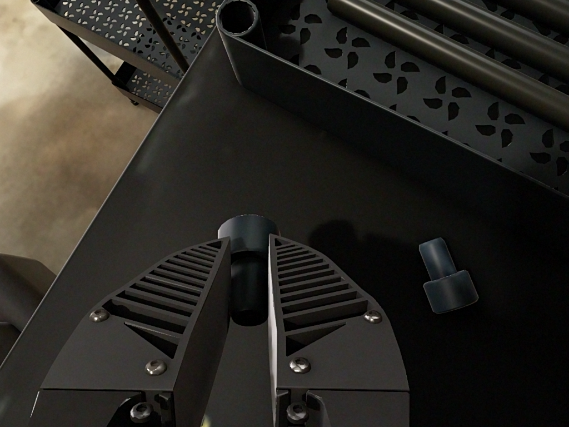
- Compute the norm of the vector from the black tiered tray rack @ (156, 21) to the dark stepped cylinder @ (435, 252). Report lengths in m.
- 0.436 m
- Give me the depth of the black tiered tray rack @ (156, 21). Report lengths in m.
- 0.516 m
- which is nearer, the metallic grey pole @ (395, 23) or point (286, 288)
- point (286, 288)
- How far is the metallic grey pole @ (395, 23) from point (283, 220) (m)?
- 0.110 m
- Based on this photo, what's the distance between point (498, 341) and point (355, 21) (m)?
- 0.168 m
- Guess how far the dark stepped cylinder @ (435, 252) is from the lens. Report lengths in m.
- 0.207 m
